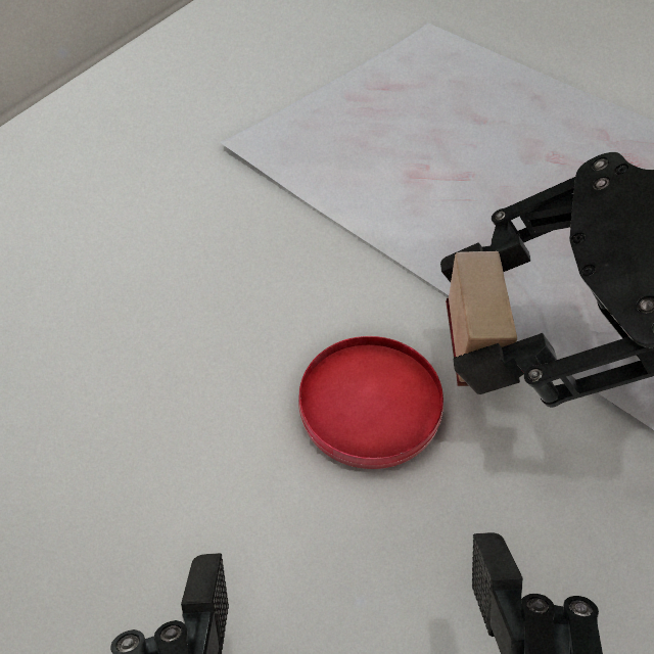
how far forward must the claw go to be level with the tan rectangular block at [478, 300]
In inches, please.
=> Something like 3.3 inches.
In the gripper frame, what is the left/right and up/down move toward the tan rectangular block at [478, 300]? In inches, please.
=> Move 2.2 inches to the right and 2.1 inches up.
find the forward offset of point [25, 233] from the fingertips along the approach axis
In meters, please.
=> Looks like 0.221 meters.
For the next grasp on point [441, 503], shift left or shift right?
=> Confirmed: right.
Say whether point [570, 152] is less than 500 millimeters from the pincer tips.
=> yes
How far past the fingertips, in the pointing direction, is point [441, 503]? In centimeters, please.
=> Close to 7.3 centimeters.
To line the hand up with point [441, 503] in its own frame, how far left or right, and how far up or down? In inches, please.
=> In the end effector's frame, pointing the fingers straight at point [441, 503] calls for a shift of 1.7 inches to the right and 1.2 inches down.
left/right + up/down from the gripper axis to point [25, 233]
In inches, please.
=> To center point [25, 233] on the tool axis, the gripper moves 6.7 inches to the left and 2.2 inches up.
